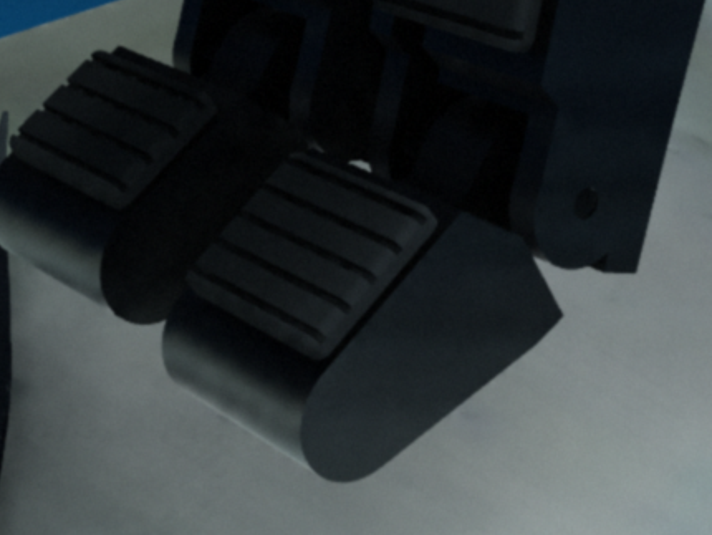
please estimate depth for the point at (595,242)
[millimeters] 178
Assess if the point at (567,93) is at a larger distance from the camera than the point at (65,489). (yes/no) no
i need the depth for the point at (545,264)
[millimeters] 303
Which is further into the scene, the point at (86,376) or the point at (224,295)? point at (86,376)
Say how far the point at (86,376) is from the point at (224,295). [millimeters] 69
Tell me the distance from the viewpoint to the point at (333,317). [millimeters] 164
If I drew a straight line from the point at (595,242) to the point at (65,489), how long would it be, in millimeters? 74
